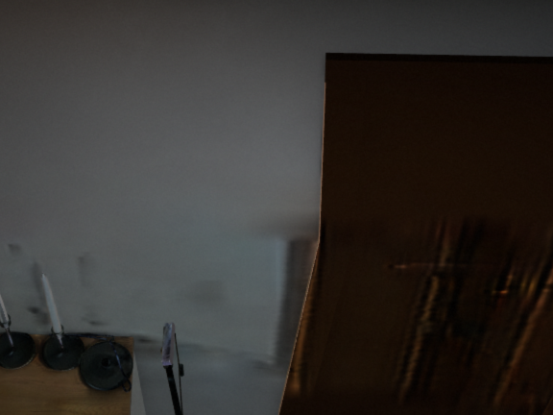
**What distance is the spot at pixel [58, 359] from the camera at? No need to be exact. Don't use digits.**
Four hundred forty-nine centimetres.

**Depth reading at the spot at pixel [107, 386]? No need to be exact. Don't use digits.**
Four hundred forty-four centimetres.

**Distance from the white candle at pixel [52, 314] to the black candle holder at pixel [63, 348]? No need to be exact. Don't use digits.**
Twenty-three centimetres.

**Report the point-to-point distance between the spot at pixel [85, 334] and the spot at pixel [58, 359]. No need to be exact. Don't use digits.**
Ten centimetres.

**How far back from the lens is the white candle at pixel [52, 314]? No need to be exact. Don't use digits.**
Four hundred twenty-seven centimetres.

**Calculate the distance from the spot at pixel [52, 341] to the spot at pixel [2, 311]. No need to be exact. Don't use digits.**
Twenty-seven centimetres.

